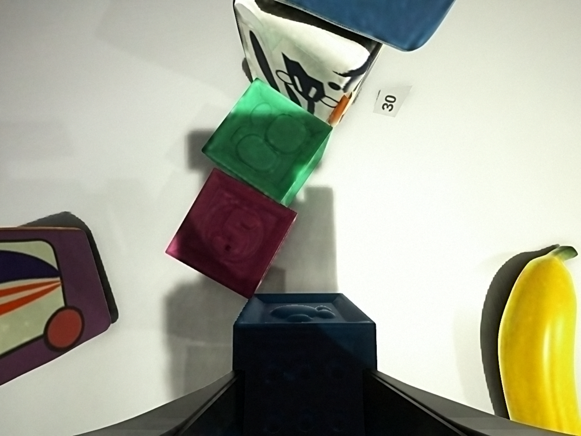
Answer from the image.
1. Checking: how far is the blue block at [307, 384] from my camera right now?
I'd estimate 91 mm.
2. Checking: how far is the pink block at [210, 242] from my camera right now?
I'd estimate 134 mm.
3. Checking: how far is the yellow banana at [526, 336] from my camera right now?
I'd estimate 149 mm.
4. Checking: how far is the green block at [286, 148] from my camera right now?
I'd estimate 137 mm.
